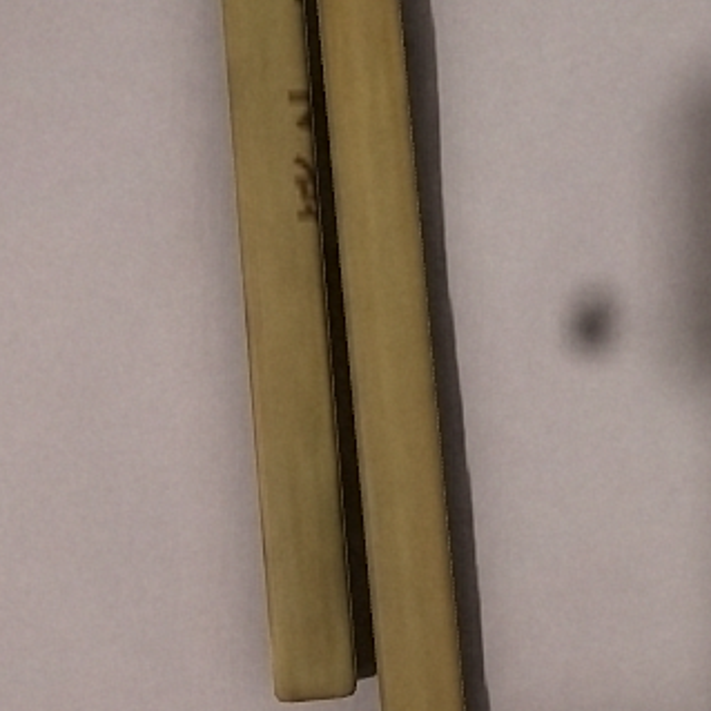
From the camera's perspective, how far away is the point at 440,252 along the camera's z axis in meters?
0.10

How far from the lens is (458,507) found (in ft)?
0.31

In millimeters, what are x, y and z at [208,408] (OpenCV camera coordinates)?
(-13, 5, 97)

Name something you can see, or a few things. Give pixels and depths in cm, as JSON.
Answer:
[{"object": "tan bamboo chopstick", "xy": [377, 170], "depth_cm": 9.0}]

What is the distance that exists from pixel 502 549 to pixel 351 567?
0.01 metres

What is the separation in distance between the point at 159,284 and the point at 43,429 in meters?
0.02

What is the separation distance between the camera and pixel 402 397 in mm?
89

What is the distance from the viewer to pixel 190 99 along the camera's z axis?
0.323 ft

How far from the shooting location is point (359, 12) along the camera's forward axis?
3.59 inches

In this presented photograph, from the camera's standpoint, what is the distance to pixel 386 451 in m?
0.09

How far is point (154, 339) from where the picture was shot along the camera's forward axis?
0.10 m

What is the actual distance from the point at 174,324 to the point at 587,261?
0.04 m

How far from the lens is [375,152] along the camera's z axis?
0.09 meters

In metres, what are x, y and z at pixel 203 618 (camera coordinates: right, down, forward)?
(-0.013, 0.023, 0.096)
